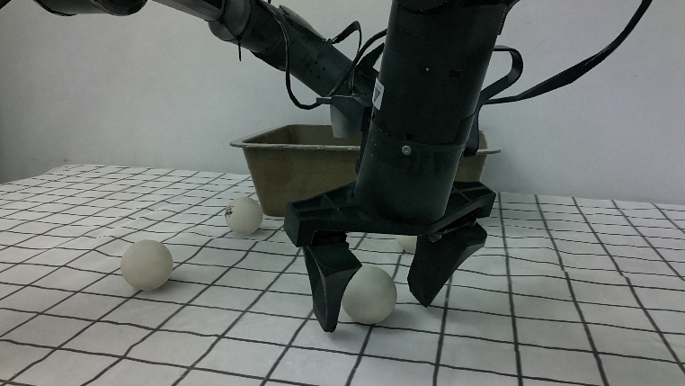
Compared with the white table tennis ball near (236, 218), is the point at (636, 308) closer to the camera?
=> yes
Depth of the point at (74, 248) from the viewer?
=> 53.2 centimeters
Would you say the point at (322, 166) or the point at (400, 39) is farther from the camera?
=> the point at (322, 166)
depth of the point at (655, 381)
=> 31.9 centimeters
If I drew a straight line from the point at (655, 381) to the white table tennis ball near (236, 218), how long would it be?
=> 39.3 centimeters
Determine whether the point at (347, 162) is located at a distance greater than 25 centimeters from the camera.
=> yes
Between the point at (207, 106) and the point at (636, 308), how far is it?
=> 70.3 centimeters
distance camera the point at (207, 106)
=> 90.9 centimeters
